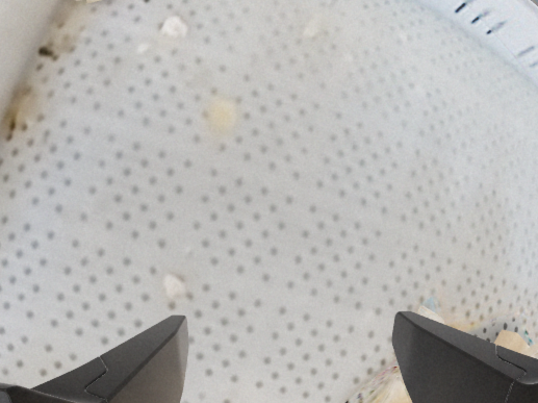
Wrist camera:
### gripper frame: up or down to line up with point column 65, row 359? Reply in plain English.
The gripper should go down.

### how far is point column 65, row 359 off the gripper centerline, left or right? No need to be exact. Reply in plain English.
Approximately 4 inches to the left.

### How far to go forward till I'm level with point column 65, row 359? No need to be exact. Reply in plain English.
2 inches more.

